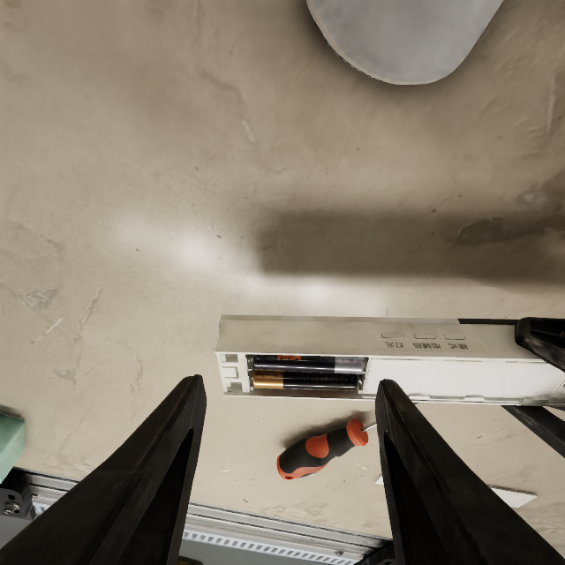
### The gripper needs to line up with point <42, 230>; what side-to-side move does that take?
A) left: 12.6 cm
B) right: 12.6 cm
A)

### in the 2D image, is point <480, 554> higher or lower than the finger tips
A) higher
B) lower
B)

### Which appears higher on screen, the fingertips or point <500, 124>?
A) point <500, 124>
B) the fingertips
A)

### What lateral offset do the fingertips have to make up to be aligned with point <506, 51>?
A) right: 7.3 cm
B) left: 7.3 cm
A)

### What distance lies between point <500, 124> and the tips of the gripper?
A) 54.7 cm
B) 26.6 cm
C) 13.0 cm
C)

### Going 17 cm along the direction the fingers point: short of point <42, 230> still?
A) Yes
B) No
B)

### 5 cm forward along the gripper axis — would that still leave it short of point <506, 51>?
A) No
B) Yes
B)

